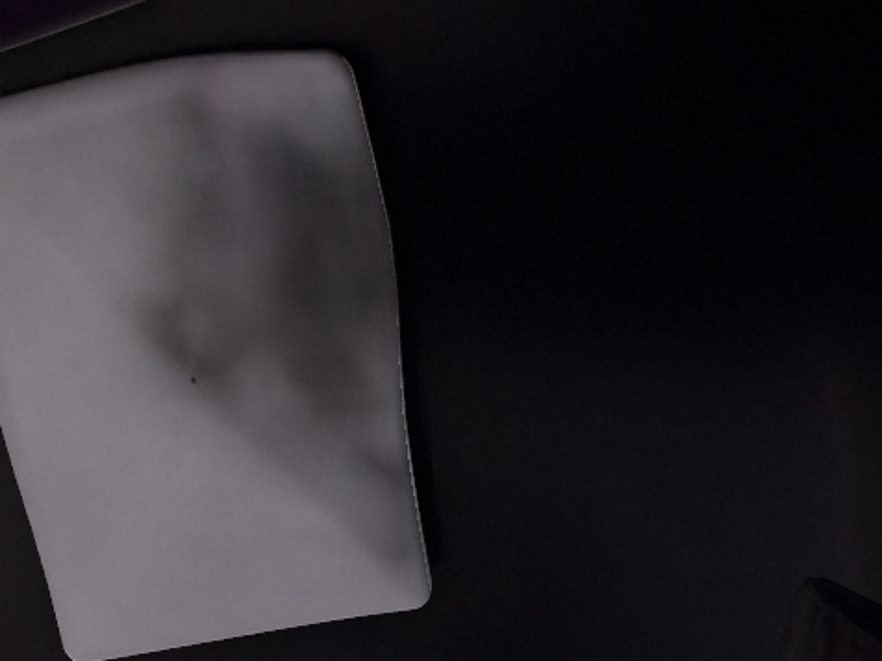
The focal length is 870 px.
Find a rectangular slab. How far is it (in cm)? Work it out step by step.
Position in the image: (243, 302)
Edges: (131, 65), (264, 631)
Span in pixels = sqrt((264 - 131)^2 + (631 - 65)^2) = 581 px
Actual span: about 13.5 cm
Distance = focal length * actual span / span in pixels = 870 * 13.5 / 581 = 20.2 cm
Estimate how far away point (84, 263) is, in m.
0.191
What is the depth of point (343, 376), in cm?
20.0
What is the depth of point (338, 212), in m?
0.189
